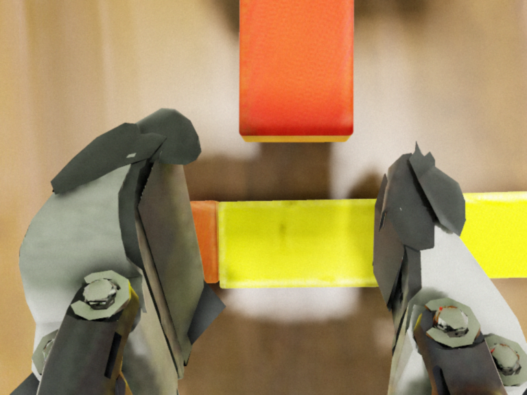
1. How far do I shift left or right to line up with the long yellow block at pixel (346, 230)? In centimeters, please. Just the number. Use signs: + is right.
2.0
2. Is point (138, 113) less than 20 cm from the gripper's fingertips? Write 1 for yes and 0 for no.
1
3. Check whether the end effector's approach axis comes within 4.6 cm of point (271, 53). Write 1 for yes and 0 for no.
1
4. Compute the lateral displacement of point (13, 66) from the center of the fingertips. In centimeters, please. Just the number. Use signs: + is right.
-10.4
5. How far does the hand need to go straight ahead to be even with the long yellow block at pixel (346, 230)? In centimeters, please. Just the number.
1.8
